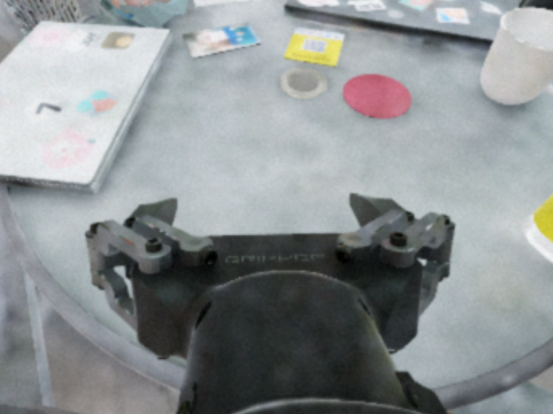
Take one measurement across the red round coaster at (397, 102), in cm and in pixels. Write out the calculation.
Physical size: about 9.2 cm
Opposite edges: (343, 96), (410, 96)
Apparent size = 410 - 343 = 67 px
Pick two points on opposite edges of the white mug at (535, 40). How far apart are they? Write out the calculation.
Physical size: about 11.1 cm
Opposite edges: (529, 8), (545, 94)
Apparent size = sqrt((545 - 529)^2 + (94 - 8)^2) = 87 px
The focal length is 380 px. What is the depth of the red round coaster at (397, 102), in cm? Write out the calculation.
Distance from the camera = focal length * physical size / apparent size = 380 * 9.2 / 67 = 52.2 cm
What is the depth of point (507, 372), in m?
0.304
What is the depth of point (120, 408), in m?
0.928
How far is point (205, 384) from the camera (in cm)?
6.7
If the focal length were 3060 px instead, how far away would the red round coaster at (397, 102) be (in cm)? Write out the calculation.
Distance from the camera = focal length * physical size / apparent size = 3060 * 9.2 / 67 = 420.2 cm
